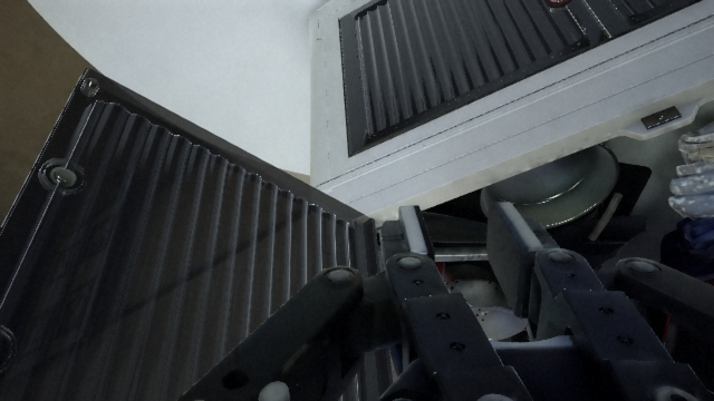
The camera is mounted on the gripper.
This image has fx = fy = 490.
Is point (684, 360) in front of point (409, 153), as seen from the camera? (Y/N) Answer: Y.
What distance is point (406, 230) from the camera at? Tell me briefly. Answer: The camera sees point (406, 230) at a depth of 14.6 cm.
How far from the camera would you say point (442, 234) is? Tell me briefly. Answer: Point (442, 234) has a depth from the camera of 36.3 cm.
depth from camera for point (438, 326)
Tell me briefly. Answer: Looking through the camera, point (438, 326) is about 9.2 cm away.
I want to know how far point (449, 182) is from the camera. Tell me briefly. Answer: Point (449, 182) lies at roughly 31.8 cm from the camera.
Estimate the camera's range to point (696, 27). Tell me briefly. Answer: The camera is separated from point (696, 27) by 29.0 cm.
